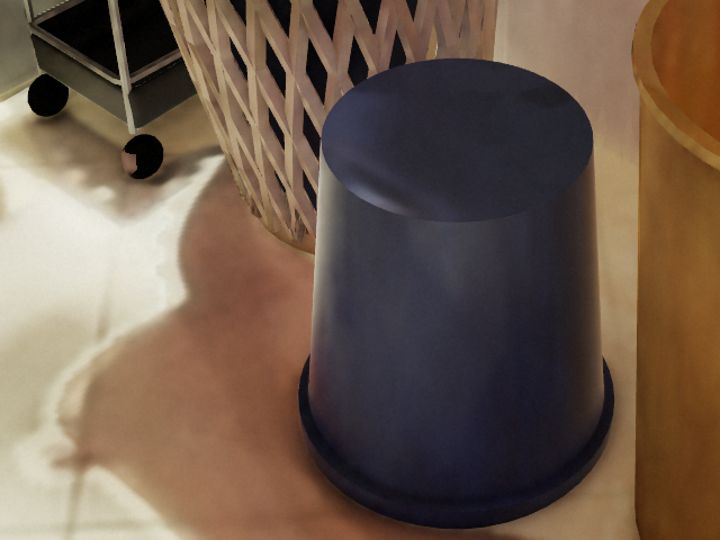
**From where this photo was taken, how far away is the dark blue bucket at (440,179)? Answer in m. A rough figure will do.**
1.2 m

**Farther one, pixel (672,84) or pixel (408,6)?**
pixel (408,6)

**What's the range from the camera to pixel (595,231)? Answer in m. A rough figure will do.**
1.2 m

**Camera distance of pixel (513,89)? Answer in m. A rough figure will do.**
1.2 m

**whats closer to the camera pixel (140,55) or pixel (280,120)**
pixel (280,120)

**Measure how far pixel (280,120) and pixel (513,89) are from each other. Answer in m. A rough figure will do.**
0.2 m

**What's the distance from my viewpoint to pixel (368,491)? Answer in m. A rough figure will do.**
1.3 m

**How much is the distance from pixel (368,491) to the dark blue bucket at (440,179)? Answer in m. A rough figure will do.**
0.3 m

